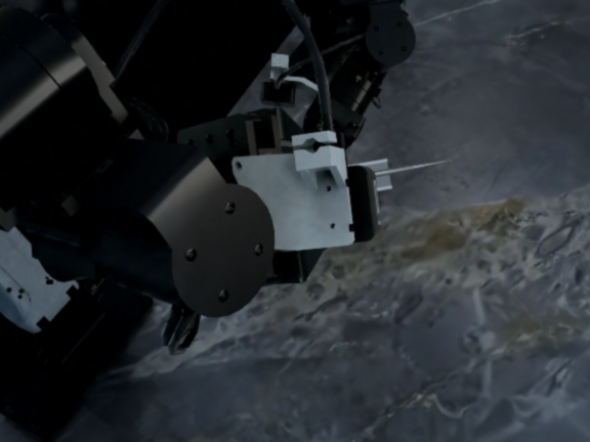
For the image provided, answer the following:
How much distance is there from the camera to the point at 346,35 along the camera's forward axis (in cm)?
101.9

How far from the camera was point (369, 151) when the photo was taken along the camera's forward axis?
92.0 cm

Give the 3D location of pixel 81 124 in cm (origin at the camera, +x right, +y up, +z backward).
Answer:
(-10.4, 4.7, -31.3)

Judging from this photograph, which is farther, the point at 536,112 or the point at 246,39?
the point at 246,39

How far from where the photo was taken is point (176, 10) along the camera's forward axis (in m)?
1.586

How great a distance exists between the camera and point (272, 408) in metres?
0.720

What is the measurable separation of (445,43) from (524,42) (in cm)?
13.4

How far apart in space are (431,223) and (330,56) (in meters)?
0.342

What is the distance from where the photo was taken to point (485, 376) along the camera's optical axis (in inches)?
28.54

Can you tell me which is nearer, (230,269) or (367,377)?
(230,269)

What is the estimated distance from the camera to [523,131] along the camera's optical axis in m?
0.926

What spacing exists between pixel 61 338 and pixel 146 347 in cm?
14.9

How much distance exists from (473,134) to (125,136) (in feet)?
2.416

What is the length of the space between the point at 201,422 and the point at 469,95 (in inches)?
24.48

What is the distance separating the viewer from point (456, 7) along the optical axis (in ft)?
3.574

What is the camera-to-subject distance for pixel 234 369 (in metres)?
0.748

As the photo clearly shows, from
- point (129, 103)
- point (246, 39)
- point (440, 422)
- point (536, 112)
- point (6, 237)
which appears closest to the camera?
point (129, 103)

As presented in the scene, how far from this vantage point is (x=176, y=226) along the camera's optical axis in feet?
0.802

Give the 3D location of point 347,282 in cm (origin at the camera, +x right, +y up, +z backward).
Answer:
(6.7, -7.9, -80.3)

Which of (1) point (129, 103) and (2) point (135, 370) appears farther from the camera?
(2) point (135, 370)

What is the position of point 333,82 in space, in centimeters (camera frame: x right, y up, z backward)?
(4.7, 16.9, -76.7)

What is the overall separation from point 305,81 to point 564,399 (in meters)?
0.479

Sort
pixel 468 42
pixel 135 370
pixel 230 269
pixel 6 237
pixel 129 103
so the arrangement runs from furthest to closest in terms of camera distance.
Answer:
pixel 468 42 > pixel 135 370 > pixel 6 237 > pixel 129 103 > pixel 230 269
